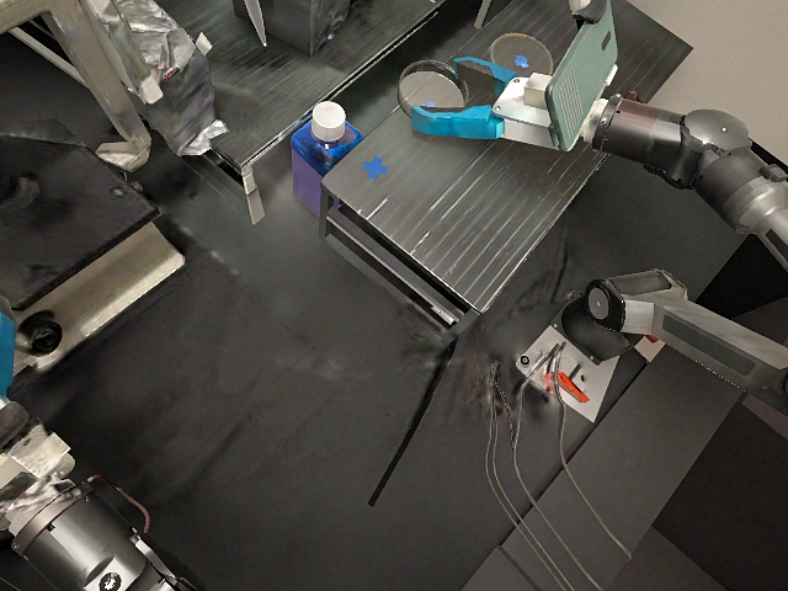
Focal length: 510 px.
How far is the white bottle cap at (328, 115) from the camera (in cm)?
58.5
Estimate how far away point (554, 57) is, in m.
0.741
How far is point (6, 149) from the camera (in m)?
0.533
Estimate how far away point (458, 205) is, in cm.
62.9
